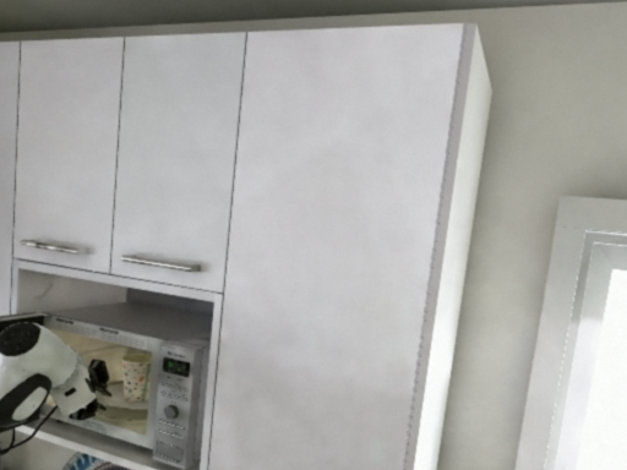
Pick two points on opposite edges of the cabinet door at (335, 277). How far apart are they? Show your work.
Physical size ≈ 38.8 cm
Edges: (226, 262), (427, 290)
Apparent size = √((427 − 226)² + (290 − 262)²) = 203 px
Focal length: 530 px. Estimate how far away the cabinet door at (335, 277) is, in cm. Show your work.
Depth = focal length × physical size ÷ apparent size = 530 × 38.8 ÷ 203 = 101.3 cm
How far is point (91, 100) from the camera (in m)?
1.137
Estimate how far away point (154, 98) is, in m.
1.074
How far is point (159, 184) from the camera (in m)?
1.085
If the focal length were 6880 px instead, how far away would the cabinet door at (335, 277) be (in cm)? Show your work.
Depth = focal length × physical size ÷ apparent size = 6880 × 38.8 ÷ 203 = 1315.0 cm
